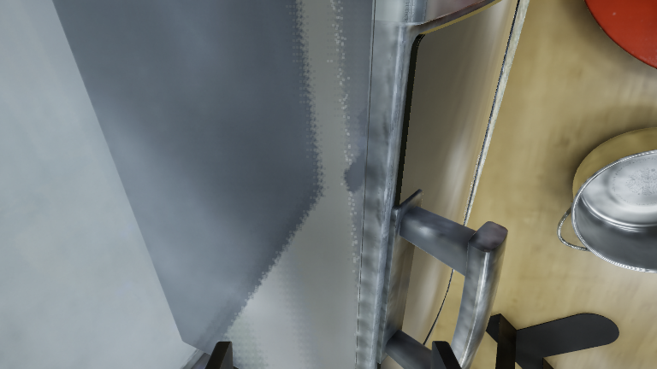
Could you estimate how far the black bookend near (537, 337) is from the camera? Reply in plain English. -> The black bookend near (537, 337) lies at roughly 500 mm from the camera.
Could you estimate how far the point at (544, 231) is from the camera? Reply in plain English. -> The point at (544, 231) lies at roughly 423 mm from the camera.
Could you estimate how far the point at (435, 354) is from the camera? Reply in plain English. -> The point at (435, 354) lies at roughly 162 mm from the camera.
